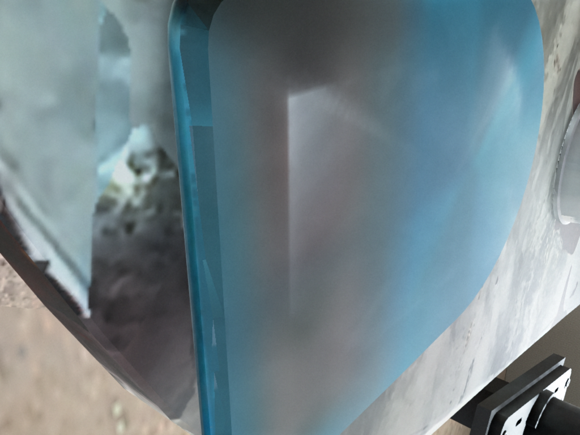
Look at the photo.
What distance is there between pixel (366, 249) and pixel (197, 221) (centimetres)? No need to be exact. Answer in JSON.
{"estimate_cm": 7}

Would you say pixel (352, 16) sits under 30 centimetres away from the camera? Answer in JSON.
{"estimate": true}

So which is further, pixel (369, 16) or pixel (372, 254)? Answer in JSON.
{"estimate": "pixel (372, 254)"}

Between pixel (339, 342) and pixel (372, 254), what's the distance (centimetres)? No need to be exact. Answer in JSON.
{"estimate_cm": 3}

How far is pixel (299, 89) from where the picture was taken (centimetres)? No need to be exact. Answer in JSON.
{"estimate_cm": 15}

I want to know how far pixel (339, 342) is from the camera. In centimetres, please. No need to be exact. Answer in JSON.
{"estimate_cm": 20}

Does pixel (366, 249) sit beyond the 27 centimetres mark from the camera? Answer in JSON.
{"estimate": false}

